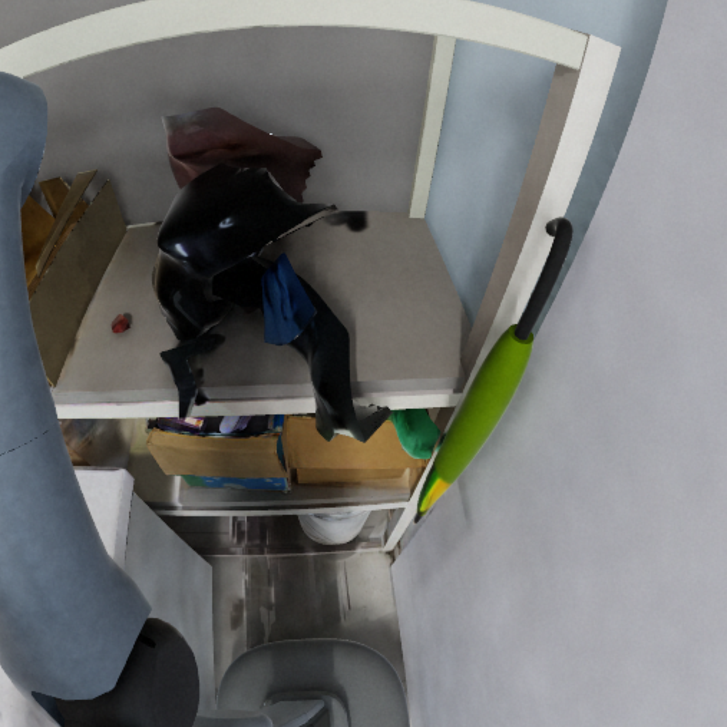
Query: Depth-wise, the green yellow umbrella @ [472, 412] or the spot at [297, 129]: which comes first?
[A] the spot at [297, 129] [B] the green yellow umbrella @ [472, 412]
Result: [B]
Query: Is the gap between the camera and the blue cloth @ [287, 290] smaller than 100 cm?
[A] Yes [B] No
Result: [A]
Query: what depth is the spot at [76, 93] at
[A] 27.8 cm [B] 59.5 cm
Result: [B]
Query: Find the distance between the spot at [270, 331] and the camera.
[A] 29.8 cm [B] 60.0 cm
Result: [B]
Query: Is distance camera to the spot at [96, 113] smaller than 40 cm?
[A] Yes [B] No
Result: [B]
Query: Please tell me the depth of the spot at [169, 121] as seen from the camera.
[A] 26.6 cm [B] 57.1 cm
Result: [B]
